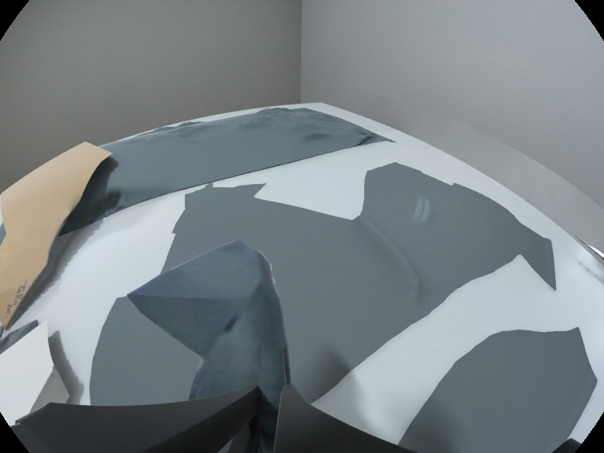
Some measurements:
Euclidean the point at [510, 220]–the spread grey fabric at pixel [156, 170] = 770 millimetres.
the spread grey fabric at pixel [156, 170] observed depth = 458 millimetres.
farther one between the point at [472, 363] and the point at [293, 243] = The point at [293, 243].
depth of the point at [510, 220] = 383 millimetres.
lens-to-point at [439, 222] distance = 370 millimetres.
